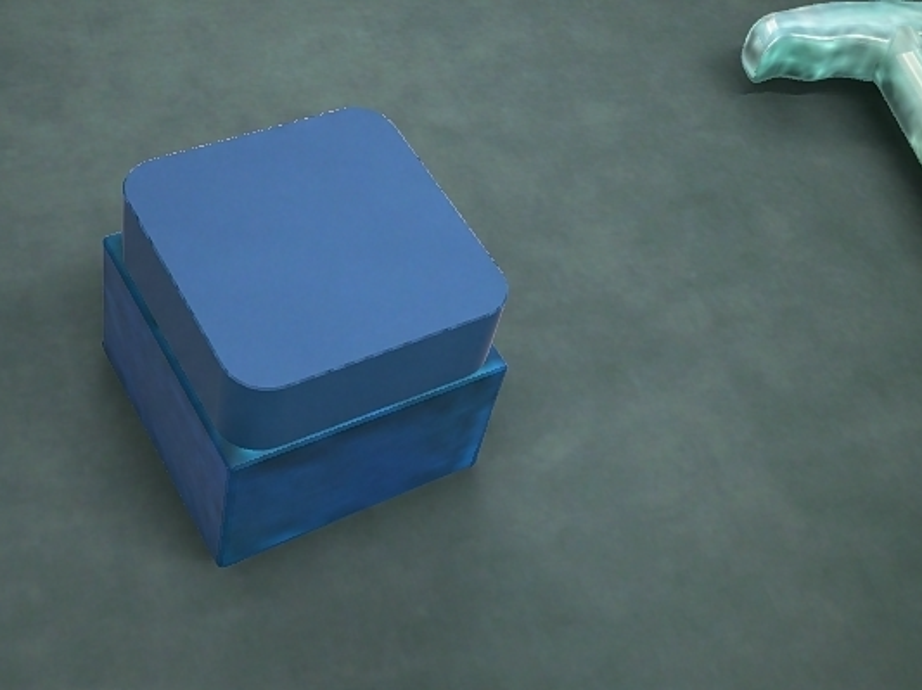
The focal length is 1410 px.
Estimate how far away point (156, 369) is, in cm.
28.3
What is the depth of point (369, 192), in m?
0.28
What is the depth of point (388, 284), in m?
0.27
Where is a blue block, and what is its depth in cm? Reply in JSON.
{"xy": [365, 331], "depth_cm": 25.9}
